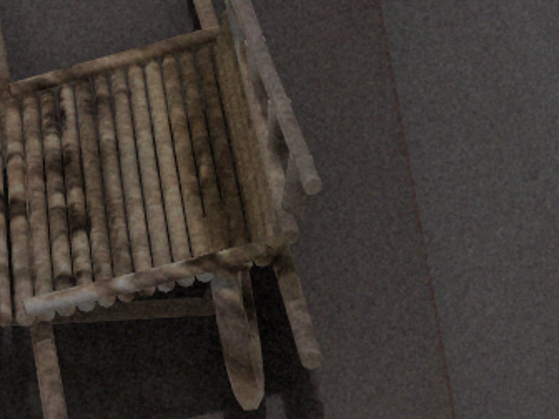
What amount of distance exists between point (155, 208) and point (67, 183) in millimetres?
18

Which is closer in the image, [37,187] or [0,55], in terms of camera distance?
[37,187]

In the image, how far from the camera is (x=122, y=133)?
32.6 cm

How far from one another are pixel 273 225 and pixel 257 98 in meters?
0.028

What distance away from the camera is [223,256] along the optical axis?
0.292 meters

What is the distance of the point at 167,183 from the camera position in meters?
0.313

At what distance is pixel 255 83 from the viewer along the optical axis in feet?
1.017

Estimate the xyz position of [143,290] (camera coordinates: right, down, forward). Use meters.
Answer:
(-0.022, 0.013, 0.293)

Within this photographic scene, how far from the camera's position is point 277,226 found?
0.289m

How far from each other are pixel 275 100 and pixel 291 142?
0.47 inches

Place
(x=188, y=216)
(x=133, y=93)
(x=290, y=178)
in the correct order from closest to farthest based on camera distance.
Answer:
(x=290, y=178), (x=188, y=216), (x=133, y=93)

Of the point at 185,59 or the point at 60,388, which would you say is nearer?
the point at 60,388

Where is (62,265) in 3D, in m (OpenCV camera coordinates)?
(-0.036, 0.009, 0.296)

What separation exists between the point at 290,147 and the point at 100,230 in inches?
1.63

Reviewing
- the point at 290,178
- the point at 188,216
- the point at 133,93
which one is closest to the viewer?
the point at 290,178

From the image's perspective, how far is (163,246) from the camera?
299mm

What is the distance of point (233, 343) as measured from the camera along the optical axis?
0.976 ft

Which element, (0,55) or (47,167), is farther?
(0,55)

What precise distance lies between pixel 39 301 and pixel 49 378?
0.012 m

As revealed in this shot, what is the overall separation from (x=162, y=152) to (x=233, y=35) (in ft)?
0.082

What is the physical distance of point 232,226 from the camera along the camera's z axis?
303mm

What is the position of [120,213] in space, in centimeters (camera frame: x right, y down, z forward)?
(-2.7, 0.1, 30.7)

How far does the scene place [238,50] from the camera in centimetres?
32.0
